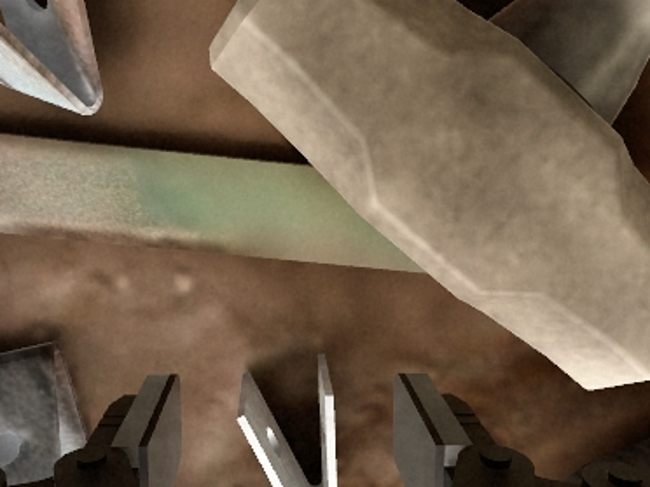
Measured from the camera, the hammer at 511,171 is 5.1 inches away.
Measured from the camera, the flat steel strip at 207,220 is 6.9 inches away.
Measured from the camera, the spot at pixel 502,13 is 5.6 inches away.
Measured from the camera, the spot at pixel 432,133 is 5.0 inches away.
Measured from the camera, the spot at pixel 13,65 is 5.5 inches away.
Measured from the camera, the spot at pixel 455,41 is 4.9 inches away.
